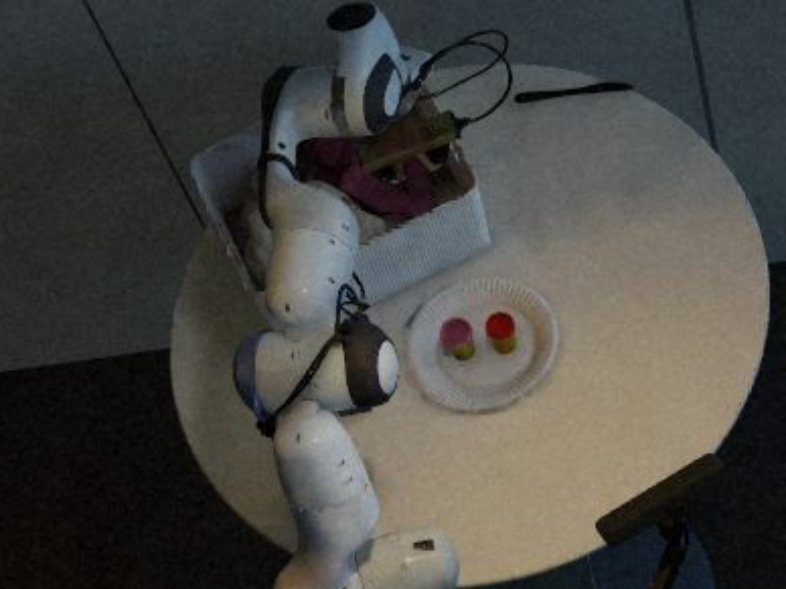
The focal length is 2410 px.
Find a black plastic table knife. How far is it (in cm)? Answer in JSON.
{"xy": [535, 96], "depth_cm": 379.3}
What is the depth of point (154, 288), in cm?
485.4
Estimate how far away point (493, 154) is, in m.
3.761
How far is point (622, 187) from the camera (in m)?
3.668
